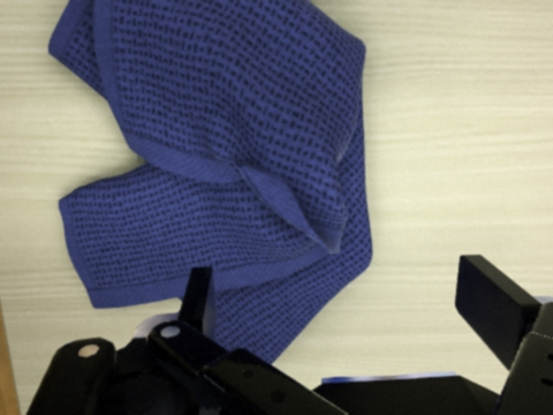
(1) what depth is point <508, 256> at
Give it in centimeters.
Solution: 30.4 centimetres
(2) For the log: distance between point <539, 51> and point <494, 133>? Give it in centimeters.
Solution: 5.1 centimetres
(3) How far are point <508, 256> and point <426, 392> from each other? Give it in centimeters.
Solution: 24.5 centimetres
(4) Now find how far point <505, 312> is from point <500, 95>. Give it in centimeters.
Solution: 18.4 centimetres
(5) What's the distance from my viewpoint to point <539, 51>? Give it in centimeters.
Solution: 26.5 centimetres
(6) distance camera point <426, 392>
Give it in centimeters.
Solution: 9.2 centimetres
